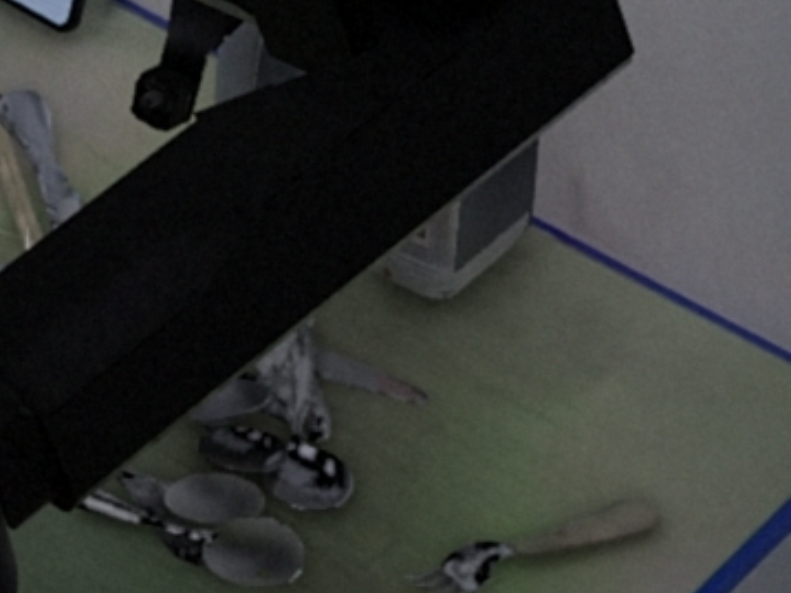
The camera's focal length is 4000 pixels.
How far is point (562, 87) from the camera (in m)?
1.711
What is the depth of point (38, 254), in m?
1.659
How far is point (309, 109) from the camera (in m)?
1.669
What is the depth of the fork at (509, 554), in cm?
218.8
